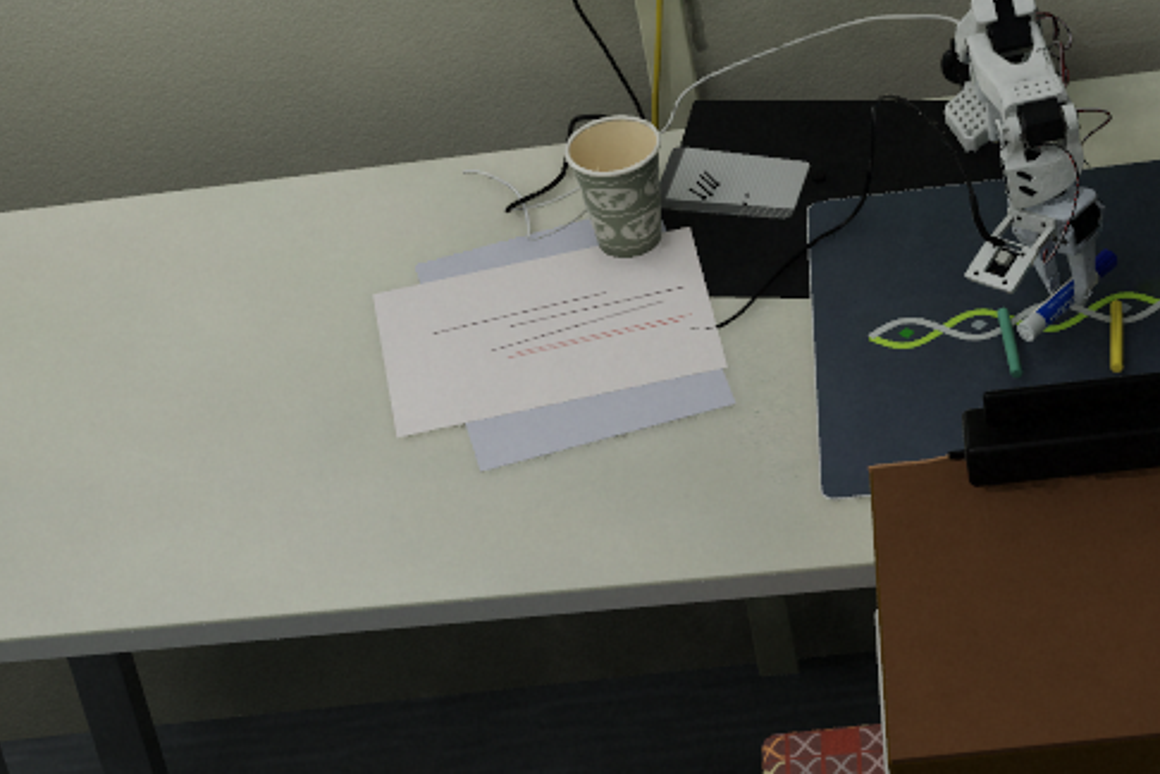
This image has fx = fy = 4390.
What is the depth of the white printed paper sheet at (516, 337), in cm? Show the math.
Actual size ≈ 28.0 cm
Opposite edges: (384, 366), (708, 296)
Size in the image = √((708 − 384)² + (366 − 296)²) = 331 px
Depth = focal length × actual size ÷ size in the image = 4390 × 28.0 ÷ 331 = 371.4 cm
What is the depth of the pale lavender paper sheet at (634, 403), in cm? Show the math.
Actual size ≈ 21.7 cm
Opposite edges: (472, 447), (727, 379)
Size in the image = √((727 − 472)² + (447 − 379)²) = 264 px
Depth = focal length × actual size ÷ size in the image = 4390 × 21.7 ÷ 264 = 360.8 cm
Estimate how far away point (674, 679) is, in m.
4.421
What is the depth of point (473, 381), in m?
3.672
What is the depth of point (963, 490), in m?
3.166
